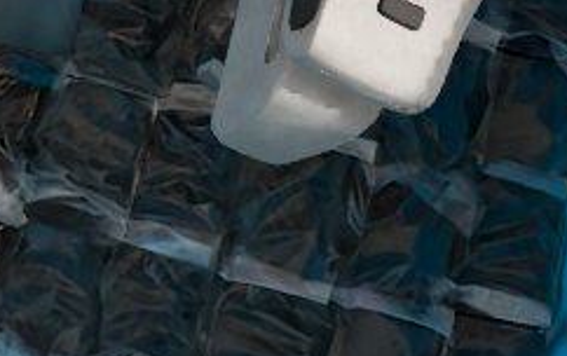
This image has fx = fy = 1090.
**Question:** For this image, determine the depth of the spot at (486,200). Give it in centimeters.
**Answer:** 55.2

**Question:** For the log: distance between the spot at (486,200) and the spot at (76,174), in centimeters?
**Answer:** 20.7

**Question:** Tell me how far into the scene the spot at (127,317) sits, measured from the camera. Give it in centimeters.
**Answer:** 52.2

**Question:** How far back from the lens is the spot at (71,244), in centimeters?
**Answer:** 53.3

